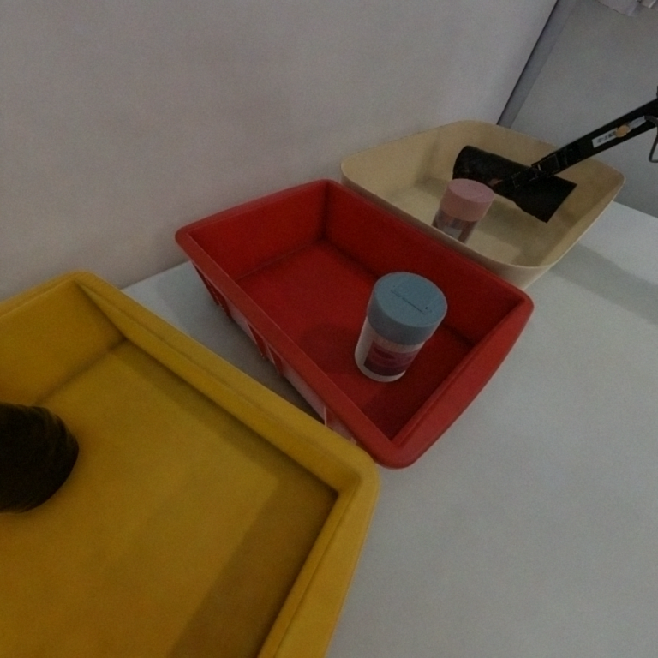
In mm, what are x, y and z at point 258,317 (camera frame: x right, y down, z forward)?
(-46, -8, 171)

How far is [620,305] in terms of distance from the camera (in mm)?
319

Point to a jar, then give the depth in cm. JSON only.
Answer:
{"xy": [385, 366], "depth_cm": 20.5}

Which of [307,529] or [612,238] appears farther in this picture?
[612,238]

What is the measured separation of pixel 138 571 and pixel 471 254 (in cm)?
31.3

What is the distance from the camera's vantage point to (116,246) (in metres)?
0.243

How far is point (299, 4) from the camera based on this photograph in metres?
0.229

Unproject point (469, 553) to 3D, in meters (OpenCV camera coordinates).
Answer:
(0.089, 0.142, 0.166)

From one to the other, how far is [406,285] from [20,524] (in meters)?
0.275

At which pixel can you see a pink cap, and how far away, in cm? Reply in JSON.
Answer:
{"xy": [453, 200], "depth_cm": 27.4}

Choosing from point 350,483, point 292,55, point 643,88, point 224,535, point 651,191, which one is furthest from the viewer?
point 651,191

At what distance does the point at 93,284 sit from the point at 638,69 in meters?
0.764

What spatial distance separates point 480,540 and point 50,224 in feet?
1.255

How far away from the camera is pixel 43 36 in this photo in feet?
0.499

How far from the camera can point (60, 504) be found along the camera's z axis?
0.160m

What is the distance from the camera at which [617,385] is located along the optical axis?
25.0 cm

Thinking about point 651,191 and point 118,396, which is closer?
point 118,396

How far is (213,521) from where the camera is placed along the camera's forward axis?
0.530 ft

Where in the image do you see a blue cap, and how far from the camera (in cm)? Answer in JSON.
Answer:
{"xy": [390, 314], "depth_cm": 16.5}

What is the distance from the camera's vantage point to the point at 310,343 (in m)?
0.244
